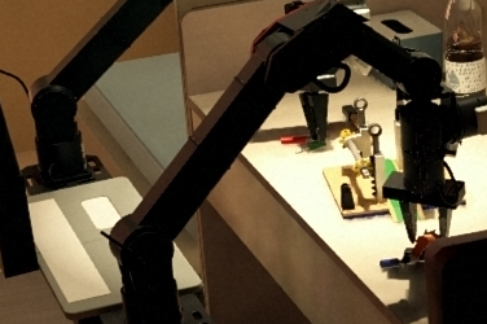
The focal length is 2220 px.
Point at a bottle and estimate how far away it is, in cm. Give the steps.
Position in the image: (466, 65)
Edges: (445, 42), (481, 40)
Size in the image = sqrt((481 - 445)**2 + (42 - 40)**2) = 36 px
Real size ~ 5.8 cm
Distance = focal length * real size / size in the image = 2220 * 5.8 / 36 = 357.7 cm
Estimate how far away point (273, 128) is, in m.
3.62
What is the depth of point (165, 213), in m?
2.83
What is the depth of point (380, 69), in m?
2.87
